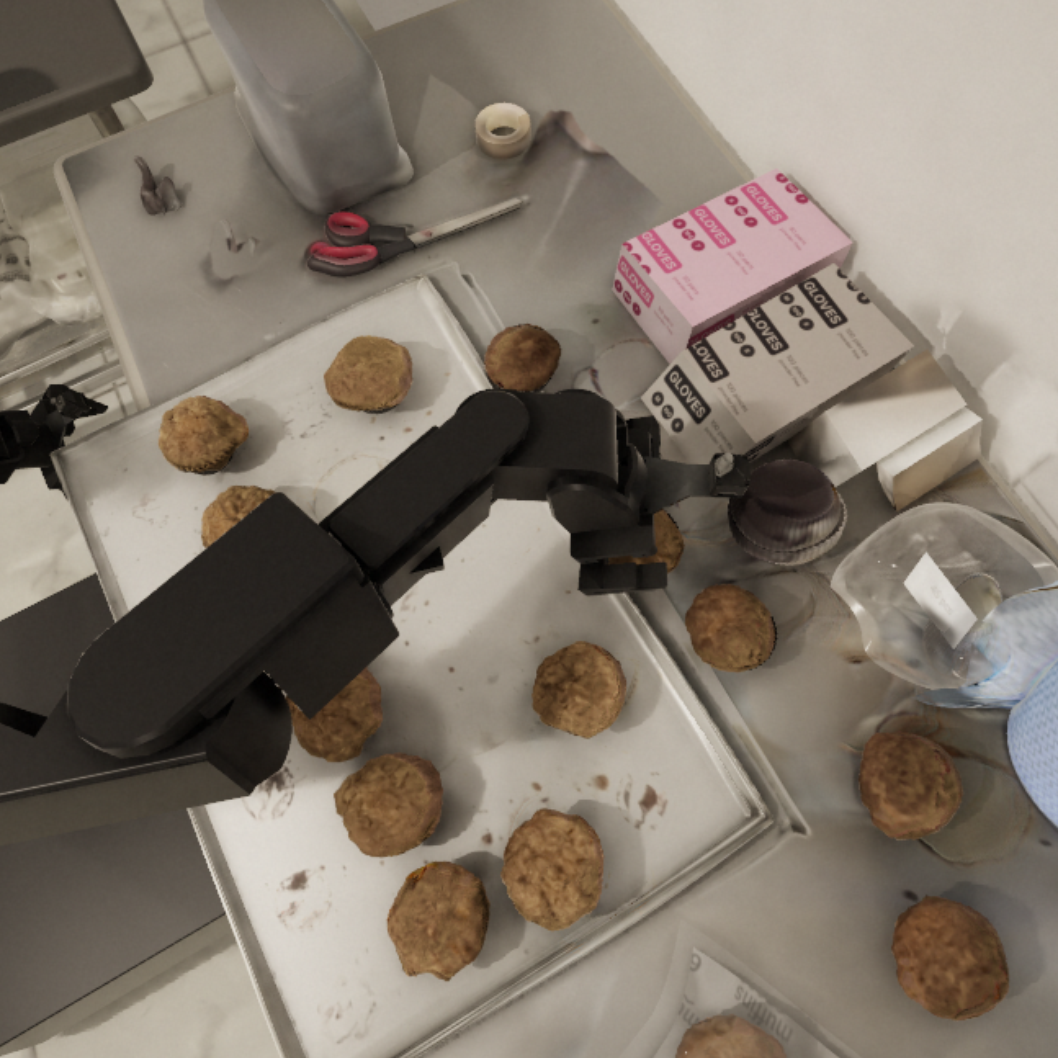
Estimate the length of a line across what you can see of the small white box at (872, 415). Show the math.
Real span ~ 6.2 cm
Edge pixels: (857, 391), (894, 450)
Apparent span = sqrt((894 - 857)**2 + (450 - 391)**2) = 70 px
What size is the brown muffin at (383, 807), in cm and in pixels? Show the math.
Real span ~ 8.1 cm
Edge pixels: (345, 827), (441, 779)
Apparent span = sqrt((441 - 345)**2 + (827 - 779)**2) = 107 px
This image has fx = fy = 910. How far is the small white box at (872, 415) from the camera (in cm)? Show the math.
Depth = focal length * real span / apparent span = 910 * 6.2 / 70 = 80.6 cm
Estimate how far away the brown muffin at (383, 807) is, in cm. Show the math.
Depth = focal length * real span / apparent span = 910 * 8.1 / 107 = 68.9 cm
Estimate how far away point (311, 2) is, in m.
0.898
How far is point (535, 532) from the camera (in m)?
0.831
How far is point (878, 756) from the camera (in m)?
0.694
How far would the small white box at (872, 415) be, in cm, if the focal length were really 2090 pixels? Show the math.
Depth = focal length * real span / apparent span = 2090 * 6.2 / 70 = 185.1 cm
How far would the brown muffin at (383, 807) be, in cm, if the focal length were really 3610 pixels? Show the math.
Depth = focal length * real span / apparent span = 3610 * 8.1 / 107 = 273.3 cm
